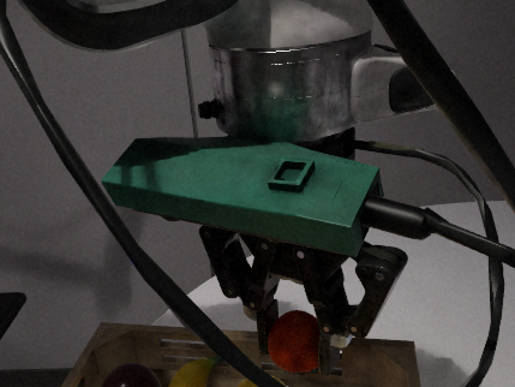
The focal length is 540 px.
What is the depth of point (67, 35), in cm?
24.9
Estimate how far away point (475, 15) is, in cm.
111.1
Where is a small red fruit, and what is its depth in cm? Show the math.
Position in the image: (289, 340)
Edges: (292, 373), (294, 310)
Apparent span = √((294 - 292)² + (373 - 310)²) = 63 px
Physical span ≈ 4.5 cm
Depth = focal length · physical span / apparent span = 540 · 4.5 / 63 = 38.6 cm
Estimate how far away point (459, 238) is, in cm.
19.8
